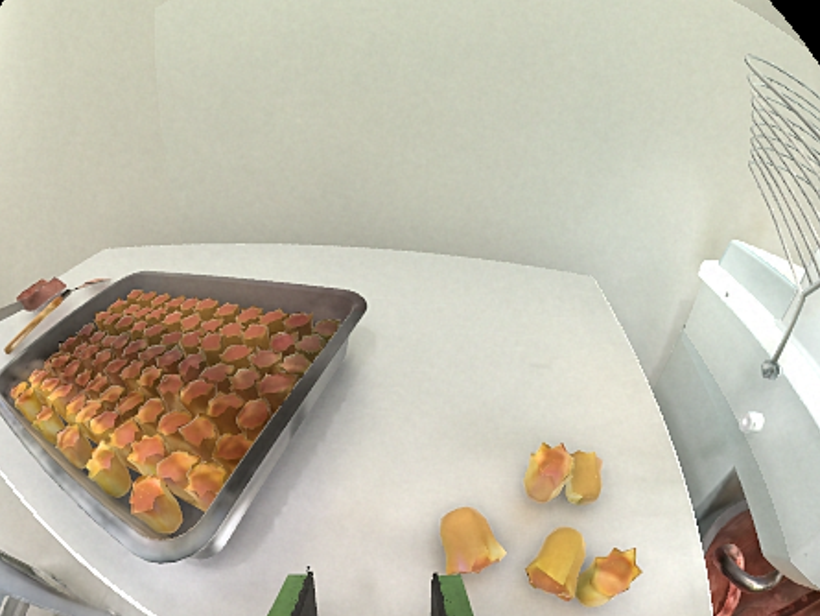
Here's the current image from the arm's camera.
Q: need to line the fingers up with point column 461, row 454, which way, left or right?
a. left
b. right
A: b.
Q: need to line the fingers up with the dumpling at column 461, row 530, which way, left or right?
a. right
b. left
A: a.
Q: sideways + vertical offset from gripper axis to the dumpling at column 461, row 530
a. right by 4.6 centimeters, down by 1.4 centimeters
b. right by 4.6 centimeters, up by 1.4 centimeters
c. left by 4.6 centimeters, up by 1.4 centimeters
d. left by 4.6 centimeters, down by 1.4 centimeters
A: a.
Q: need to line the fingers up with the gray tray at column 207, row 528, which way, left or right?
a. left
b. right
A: a.
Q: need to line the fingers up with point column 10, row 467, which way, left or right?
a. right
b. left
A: b.
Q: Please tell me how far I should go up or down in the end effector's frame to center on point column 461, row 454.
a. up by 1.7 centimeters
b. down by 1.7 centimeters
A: a.
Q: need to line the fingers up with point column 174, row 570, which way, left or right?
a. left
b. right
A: a.
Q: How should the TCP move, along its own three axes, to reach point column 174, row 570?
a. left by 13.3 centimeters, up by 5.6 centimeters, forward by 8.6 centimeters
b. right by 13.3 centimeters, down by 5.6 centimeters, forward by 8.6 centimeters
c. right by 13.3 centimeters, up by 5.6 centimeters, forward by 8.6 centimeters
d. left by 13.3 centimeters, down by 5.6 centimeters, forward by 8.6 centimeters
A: d.
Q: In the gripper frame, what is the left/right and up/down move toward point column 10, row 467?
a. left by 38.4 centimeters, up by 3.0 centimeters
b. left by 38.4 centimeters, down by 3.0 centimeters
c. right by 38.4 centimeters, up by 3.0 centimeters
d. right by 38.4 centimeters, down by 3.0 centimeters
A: b.
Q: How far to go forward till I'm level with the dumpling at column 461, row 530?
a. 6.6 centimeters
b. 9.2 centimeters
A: b.
